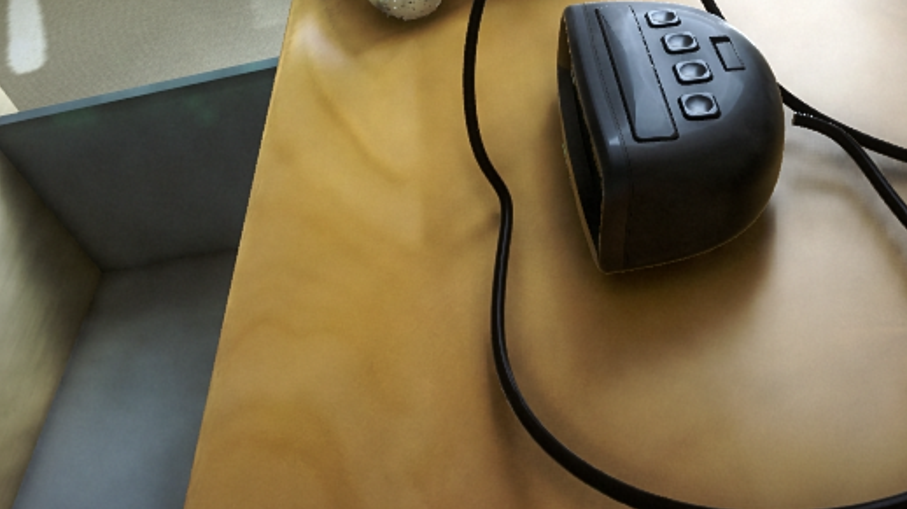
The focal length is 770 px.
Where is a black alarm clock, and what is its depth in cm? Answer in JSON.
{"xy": [706, 142], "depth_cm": 21.2}
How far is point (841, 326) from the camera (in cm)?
20.4
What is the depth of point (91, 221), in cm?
58.3
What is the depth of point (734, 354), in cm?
20.5
